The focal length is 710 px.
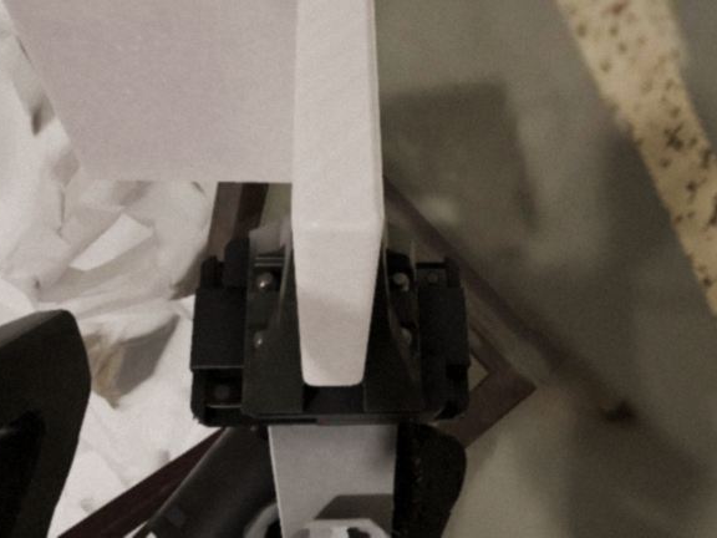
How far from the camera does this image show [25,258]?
1.979 ft

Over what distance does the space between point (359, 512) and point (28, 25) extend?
0.175m

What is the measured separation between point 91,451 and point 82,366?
0.892m

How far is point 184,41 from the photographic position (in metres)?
0.189

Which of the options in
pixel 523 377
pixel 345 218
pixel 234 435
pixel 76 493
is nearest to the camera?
pixel 345 218

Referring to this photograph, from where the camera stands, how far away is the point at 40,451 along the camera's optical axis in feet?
0.300

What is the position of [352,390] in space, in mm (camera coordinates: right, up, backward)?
(-2, -43, -250)

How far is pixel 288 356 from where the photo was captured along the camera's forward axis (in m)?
0.221

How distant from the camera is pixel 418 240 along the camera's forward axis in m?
0.479

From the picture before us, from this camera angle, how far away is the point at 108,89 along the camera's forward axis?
0.204m

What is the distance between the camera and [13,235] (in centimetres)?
57.7

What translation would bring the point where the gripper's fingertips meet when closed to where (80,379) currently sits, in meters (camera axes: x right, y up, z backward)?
(-0.046, -0.005, -0.002)

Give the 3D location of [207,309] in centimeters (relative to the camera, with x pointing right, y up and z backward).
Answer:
(-5.6, -1.5, -26.5)

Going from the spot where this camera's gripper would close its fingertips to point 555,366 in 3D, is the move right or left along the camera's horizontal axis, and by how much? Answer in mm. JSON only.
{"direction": "right", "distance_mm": 120}

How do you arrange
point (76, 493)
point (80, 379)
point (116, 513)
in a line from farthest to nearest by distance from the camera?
point (76, 493)
point (116, 513)
point (80, 379)

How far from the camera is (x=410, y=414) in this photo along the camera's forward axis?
25.0 cm

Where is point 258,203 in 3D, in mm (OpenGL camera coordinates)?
(-89, 58, -638)

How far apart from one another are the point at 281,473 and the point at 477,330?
236 mm

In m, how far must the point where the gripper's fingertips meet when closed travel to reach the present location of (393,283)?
0.150

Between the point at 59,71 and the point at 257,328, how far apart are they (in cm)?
10.0

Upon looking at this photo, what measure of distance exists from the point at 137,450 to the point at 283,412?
0.644 metres

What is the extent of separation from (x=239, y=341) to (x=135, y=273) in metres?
0.464

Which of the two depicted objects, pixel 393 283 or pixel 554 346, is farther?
pixel 554 346

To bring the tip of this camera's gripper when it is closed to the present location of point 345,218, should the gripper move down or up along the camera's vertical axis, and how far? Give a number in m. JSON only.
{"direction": "up", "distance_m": 0.020}

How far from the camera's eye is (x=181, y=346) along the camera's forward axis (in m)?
0.838

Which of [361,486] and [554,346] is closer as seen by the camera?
[361,486]

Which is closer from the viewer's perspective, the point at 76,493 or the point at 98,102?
the point at 98,102
